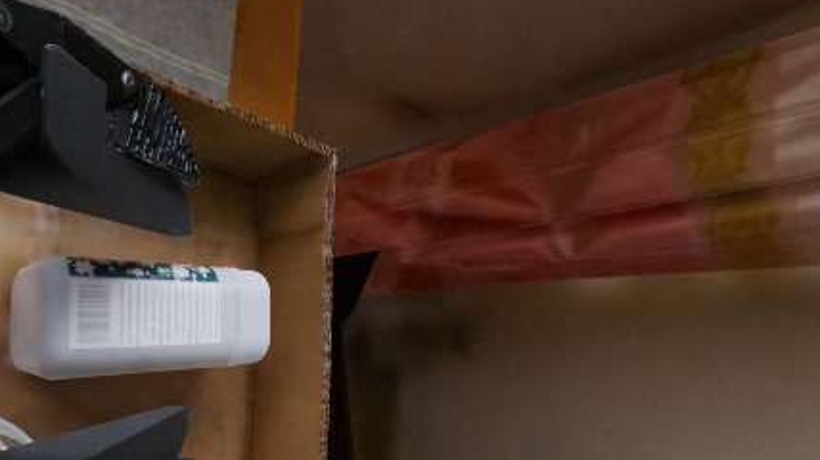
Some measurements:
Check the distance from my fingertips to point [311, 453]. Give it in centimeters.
From the end effector fingertips to point [311, 453] it is 8.5cm.

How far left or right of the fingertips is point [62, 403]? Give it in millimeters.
Relative to the jaws, the side-to-side position of point [62, 403] is 58mm to the left.

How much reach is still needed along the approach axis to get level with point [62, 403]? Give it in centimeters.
Measured along the approach axis, the fingertips are short of point [62, 403] by 0.5cm.

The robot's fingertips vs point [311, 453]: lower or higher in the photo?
In the photo, the robot's fingertips appear higher than point [311, 453].

